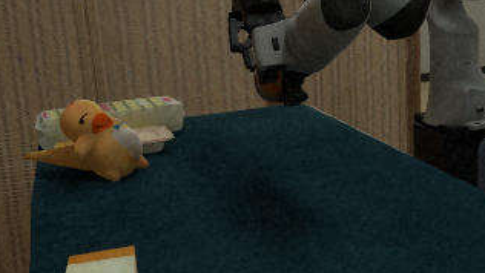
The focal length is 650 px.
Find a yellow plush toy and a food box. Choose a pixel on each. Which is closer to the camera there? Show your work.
Yellow plush toy: pixel (91, 124), depth ≈ 121.9 cm
Food box: pixel (164, 132), depth ≈ 144.3 cm
Comparison: 121.9 < 144.3
Closer: yellow plush toy
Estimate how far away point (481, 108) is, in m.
1.44
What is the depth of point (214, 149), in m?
1.41
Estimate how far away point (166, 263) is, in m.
0.87
